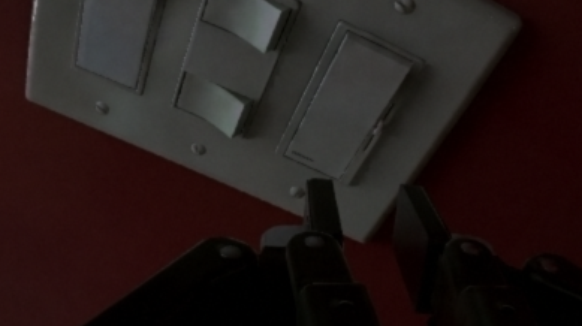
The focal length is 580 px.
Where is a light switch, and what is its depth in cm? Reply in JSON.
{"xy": [380, 74], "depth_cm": 19.1}
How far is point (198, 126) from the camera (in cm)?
23.5
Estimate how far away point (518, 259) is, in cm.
24.8
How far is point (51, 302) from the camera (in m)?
0.38
